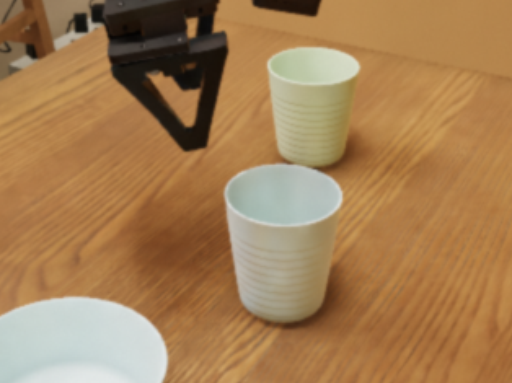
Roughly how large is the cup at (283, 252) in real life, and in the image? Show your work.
True size ~ 10.4 cm
Edge pixels: (283, 164), (283, 322)
Size in pixels = 322 - 164 = 158 px
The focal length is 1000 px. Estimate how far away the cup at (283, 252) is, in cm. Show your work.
Distance = focal length * true size / size in pixels = 1000 * 10.4 / 158 = 65.8 cm
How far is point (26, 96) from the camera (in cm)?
97.9
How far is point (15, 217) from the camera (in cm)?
77.9
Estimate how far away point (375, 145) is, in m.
0.876
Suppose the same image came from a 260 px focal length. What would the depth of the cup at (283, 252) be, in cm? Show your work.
Distance = focal length * true size / size in pixels = 260 * 10.4 / 158 = 17.1 cm
